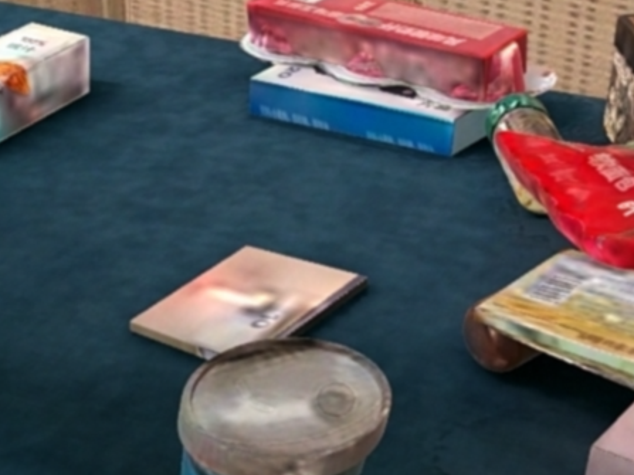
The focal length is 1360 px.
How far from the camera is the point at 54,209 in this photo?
81.3cm

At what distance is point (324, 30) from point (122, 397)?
0.36 metres

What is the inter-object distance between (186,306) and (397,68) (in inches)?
10.82

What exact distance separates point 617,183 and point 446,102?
20.3cm

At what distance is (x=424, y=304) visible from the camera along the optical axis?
28.31 inches

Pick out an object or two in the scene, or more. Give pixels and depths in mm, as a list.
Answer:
- flat pack [258,299]: 711 mm

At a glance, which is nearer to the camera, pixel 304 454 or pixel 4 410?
pixel 304 454

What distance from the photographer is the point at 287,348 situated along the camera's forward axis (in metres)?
0.55

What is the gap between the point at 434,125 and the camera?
0.87 m

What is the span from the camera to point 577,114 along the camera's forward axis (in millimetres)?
932

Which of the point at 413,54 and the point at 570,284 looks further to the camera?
the point at 413,54

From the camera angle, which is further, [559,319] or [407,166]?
[407,166]

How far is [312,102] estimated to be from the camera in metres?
0.90

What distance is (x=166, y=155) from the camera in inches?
34.50

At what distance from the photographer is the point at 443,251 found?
767 millimetres

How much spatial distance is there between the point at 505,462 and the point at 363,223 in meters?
0.23

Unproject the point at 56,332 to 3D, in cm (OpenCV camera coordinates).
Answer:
(-13.2, 4.8, 69.8)

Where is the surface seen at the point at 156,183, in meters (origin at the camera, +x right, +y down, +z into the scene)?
(-0.098, -0.033, 0.842)
